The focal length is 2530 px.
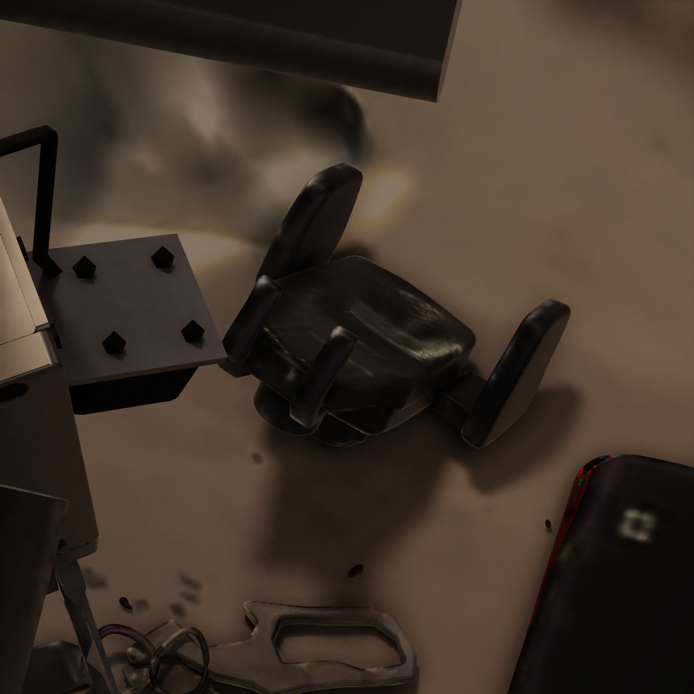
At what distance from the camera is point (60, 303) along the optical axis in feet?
1.474

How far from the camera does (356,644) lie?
643mm

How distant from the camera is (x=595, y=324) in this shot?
2.235 feet

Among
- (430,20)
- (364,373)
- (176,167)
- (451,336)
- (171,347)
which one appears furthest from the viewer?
(176,167)

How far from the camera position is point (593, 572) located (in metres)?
0.639

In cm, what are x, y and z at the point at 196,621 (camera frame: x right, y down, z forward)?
(-3.8, 7.0, 64.5)

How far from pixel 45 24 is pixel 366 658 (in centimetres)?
41.4

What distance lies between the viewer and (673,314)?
683 millimetres

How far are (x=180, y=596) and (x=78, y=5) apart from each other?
41.8cm

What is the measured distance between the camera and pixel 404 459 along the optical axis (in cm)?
66.4

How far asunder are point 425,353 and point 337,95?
0.101 m

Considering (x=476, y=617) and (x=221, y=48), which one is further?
(x=476, y=617)

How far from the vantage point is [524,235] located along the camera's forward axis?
27.25 inches

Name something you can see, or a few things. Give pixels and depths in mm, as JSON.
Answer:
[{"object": "black phone holder", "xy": [311, 320], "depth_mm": 626}]

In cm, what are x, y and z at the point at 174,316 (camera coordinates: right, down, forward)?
(-3.1, -0.5, 45.8)

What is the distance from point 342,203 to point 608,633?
0.132 metres

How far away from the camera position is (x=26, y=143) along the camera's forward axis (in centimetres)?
40.7

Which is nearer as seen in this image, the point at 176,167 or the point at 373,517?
the point at 373,517
